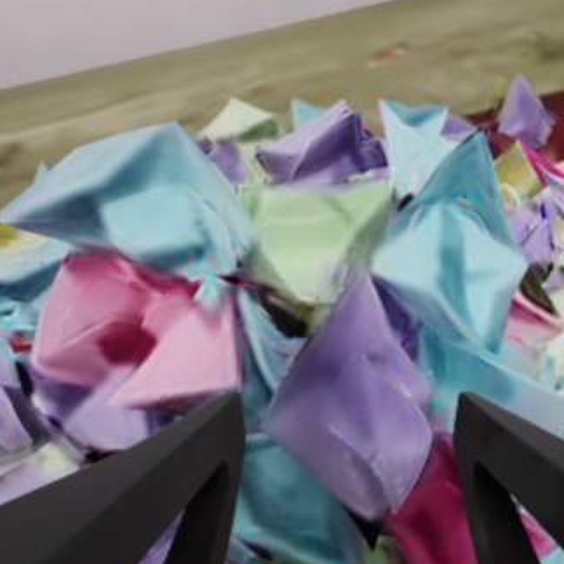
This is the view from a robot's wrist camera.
Prompt: How far left/right must the TCP travel to sit in line with the surface at [103, 192]? I need it in cm. Tell me briefly.
Response: Approximately 6 centimeters to the left.

Prompt: Using the camera on my hand, how far up or down is the surface at [496, 117] from where I point? I need it in cm. Answer in a sentence.
Response: Go 6 centimeters up.

Prompt: What's the straight-line gap from fingertip to the surface at [216, 241]? I need it in cm. Tell me briefly.
Response: 6 centimeters in a straight line.

